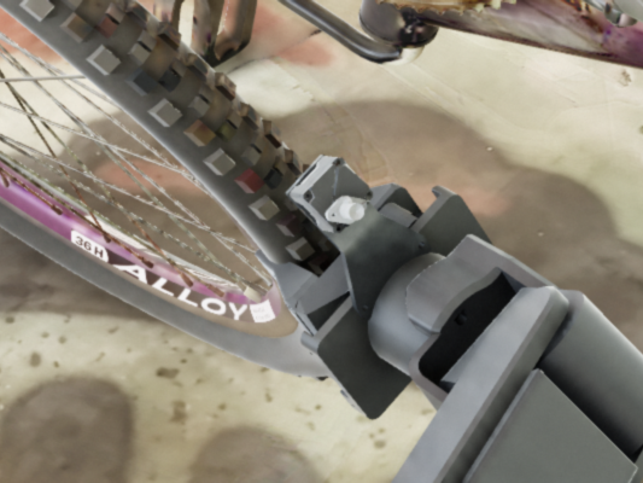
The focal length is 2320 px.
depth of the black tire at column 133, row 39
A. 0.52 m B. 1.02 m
B.
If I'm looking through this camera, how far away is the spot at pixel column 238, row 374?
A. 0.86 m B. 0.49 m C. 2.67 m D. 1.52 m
D.
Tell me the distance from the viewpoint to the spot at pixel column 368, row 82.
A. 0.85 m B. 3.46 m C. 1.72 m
C.
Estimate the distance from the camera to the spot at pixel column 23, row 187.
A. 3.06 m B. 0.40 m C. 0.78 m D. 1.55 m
D.
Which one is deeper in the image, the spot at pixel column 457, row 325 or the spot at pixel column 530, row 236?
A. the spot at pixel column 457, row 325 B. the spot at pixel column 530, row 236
B.
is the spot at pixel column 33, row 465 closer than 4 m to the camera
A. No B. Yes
B.
